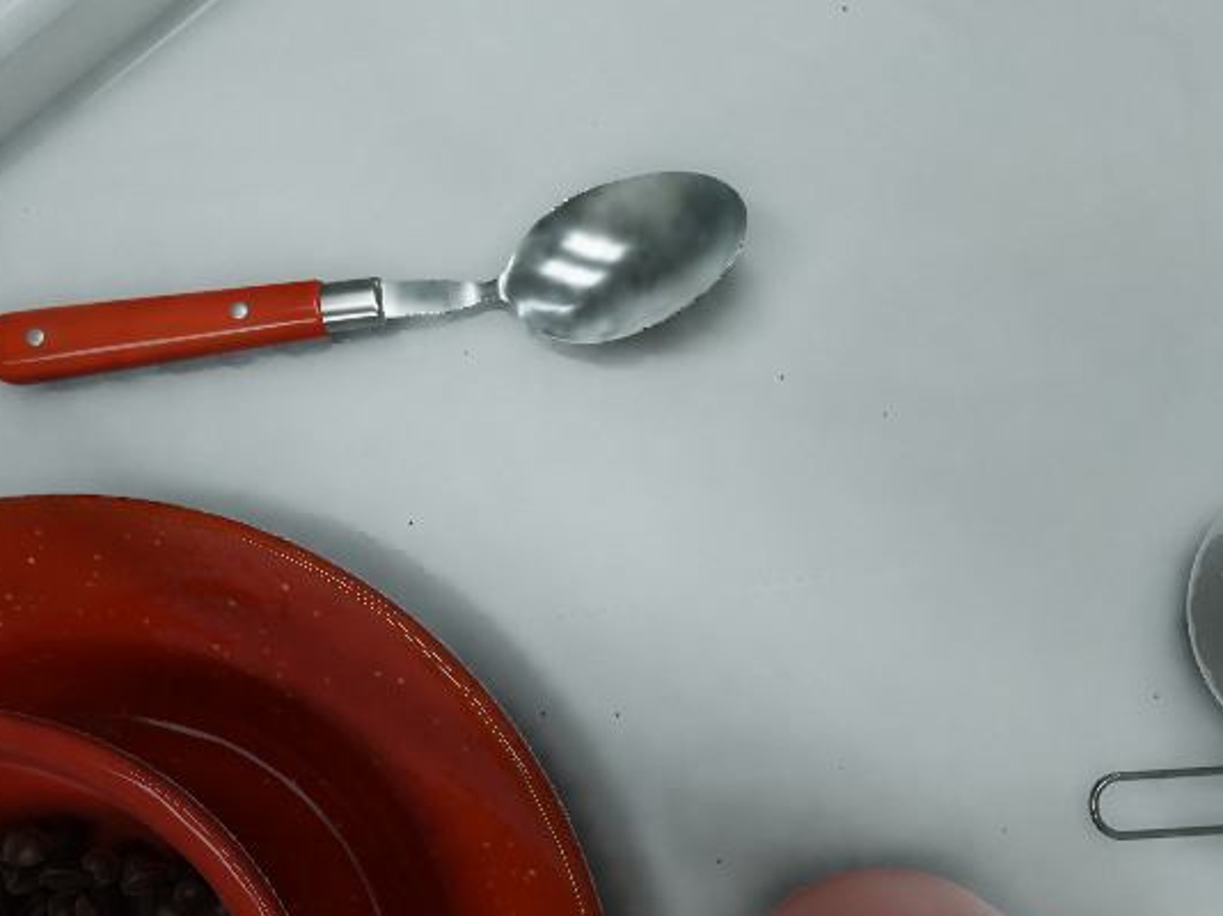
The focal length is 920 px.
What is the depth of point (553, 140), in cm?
24.6
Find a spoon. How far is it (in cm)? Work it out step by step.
Pixel: (653, 232)
Opposite edges: (41, 384), (746, 231)
Span in pixels = √((746 - 41)² + (384 - 231)²) = 721 px
Actual span ≈ 18.0 cm
Distance = focal length · actual span / span in pixels = 920 · 18.0 / 721 = 23.0 cm
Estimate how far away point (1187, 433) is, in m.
0.236
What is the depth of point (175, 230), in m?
0.243
